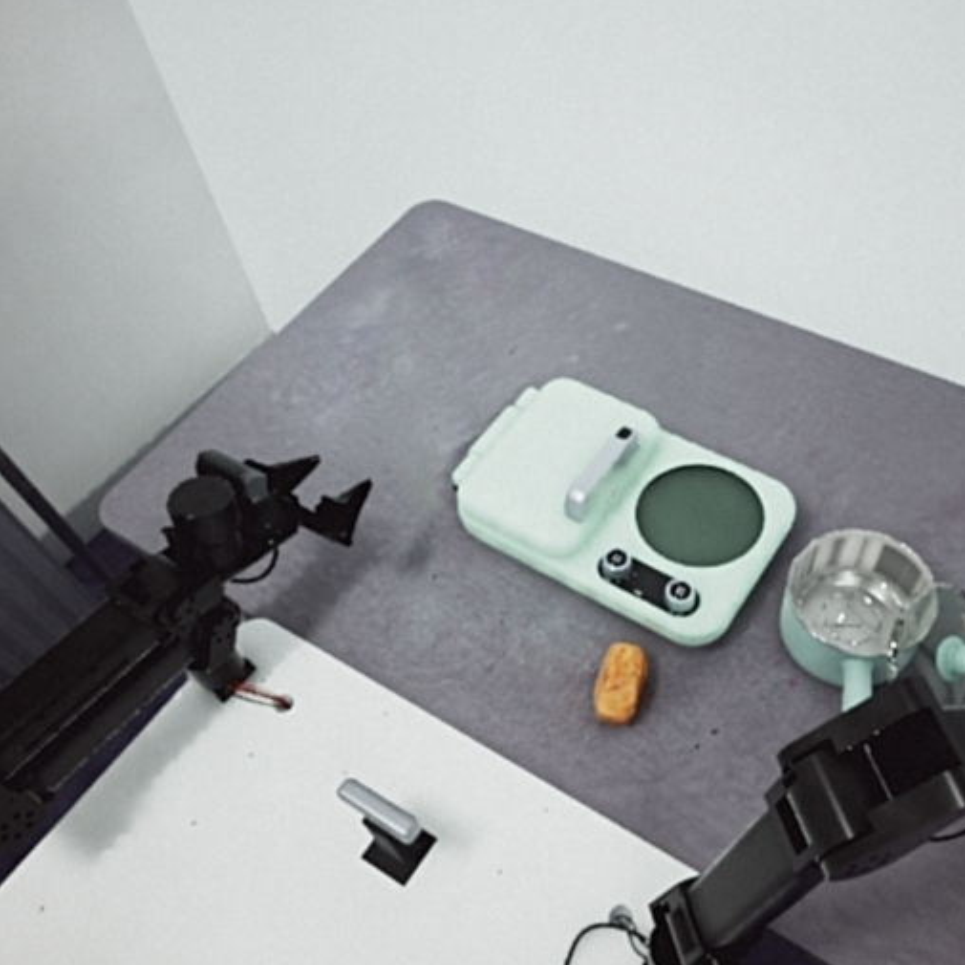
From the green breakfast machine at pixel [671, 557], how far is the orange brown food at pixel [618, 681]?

7.0in

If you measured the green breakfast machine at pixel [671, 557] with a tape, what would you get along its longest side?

15.4in

